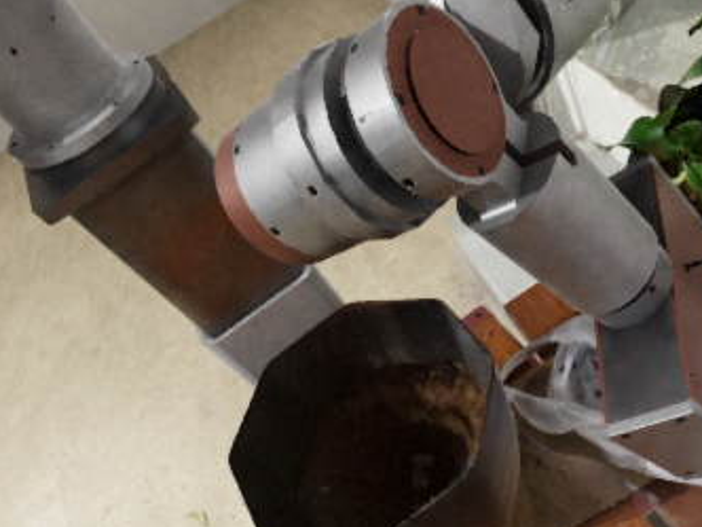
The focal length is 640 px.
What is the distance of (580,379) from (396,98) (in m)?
0.341

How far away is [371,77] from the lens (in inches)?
8.46

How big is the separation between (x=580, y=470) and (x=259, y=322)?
385 mm

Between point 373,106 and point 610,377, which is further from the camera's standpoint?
point 610,377

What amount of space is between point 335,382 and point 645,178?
267mm

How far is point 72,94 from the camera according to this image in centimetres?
57.9

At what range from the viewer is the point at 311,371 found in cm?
47.7

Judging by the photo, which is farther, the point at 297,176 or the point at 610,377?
the point at 610,377

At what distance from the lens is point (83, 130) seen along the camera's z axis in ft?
1.910

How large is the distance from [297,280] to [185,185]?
0.478 feet

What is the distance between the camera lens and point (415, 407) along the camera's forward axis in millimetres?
476

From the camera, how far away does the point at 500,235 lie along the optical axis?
248mm

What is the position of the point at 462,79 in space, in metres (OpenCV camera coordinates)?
(0.040, -0.062, 0.232)

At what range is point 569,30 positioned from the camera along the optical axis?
333mm

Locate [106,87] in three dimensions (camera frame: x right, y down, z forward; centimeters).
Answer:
(-18.3, -13.0, 59.5)

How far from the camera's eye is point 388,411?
480 millimetres

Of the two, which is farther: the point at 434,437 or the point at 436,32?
the point at 434,437
